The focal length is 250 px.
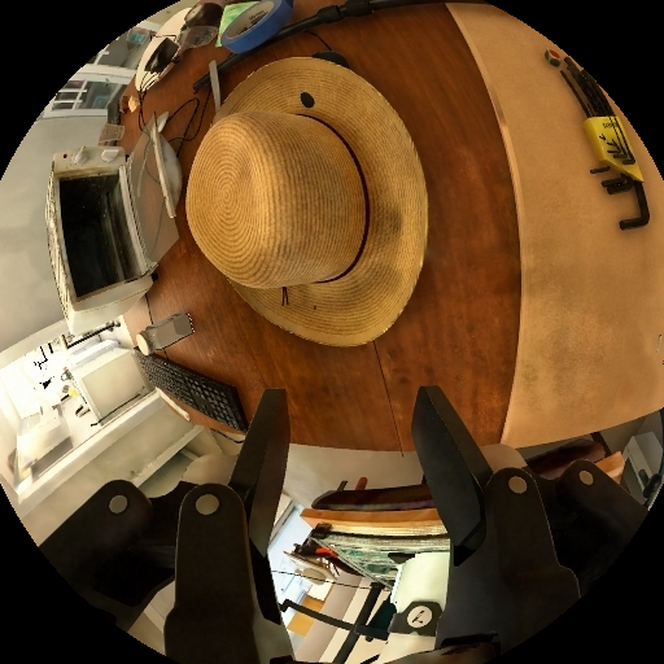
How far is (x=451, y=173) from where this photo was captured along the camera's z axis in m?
0.188

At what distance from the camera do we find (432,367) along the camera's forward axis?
27.5 cm

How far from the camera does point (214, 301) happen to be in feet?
1.245

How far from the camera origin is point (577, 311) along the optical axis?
0.176 m

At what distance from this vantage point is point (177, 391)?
544 mm

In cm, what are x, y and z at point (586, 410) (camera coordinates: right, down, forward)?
(33.8, 10.4, 19.7)

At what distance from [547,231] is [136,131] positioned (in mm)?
762

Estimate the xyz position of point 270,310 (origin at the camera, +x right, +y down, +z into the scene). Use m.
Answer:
(-0.078, -0.027, 0.312)

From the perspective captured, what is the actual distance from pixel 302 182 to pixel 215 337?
1.146 ft

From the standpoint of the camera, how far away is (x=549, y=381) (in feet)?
0.705

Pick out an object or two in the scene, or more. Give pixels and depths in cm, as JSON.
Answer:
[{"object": "straw hat", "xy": [353, 232], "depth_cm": 18.7}, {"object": "white toaster oven", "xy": [156, 186], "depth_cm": 29.5}, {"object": "black keyboard", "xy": [206, 398], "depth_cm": 48.1}, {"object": "glass jar", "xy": [175, 328], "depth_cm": 39.3}]

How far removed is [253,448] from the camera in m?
0.050

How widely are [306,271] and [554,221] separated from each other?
24.5 cm

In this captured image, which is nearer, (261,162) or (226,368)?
(261,162)

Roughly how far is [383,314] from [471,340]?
10.6cm

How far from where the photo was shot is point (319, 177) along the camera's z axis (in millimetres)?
146

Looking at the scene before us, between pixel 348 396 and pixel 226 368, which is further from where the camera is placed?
pixel 226 368
